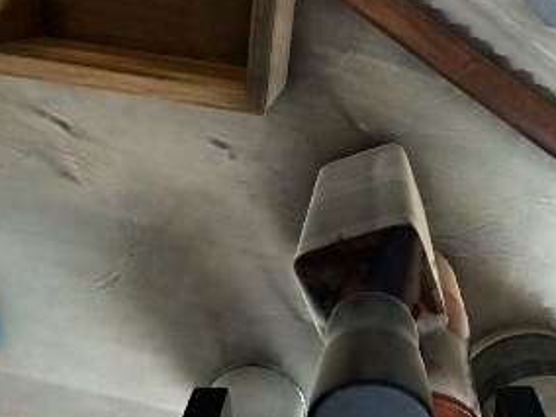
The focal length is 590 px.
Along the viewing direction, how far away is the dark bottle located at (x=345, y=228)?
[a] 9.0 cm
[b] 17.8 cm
[b]

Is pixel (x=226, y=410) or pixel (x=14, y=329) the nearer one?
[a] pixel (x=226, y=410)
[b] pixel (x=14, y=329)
[a]

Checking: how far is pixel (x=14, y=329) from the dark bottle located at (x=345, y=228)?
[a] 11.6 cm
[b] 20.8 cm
[b]

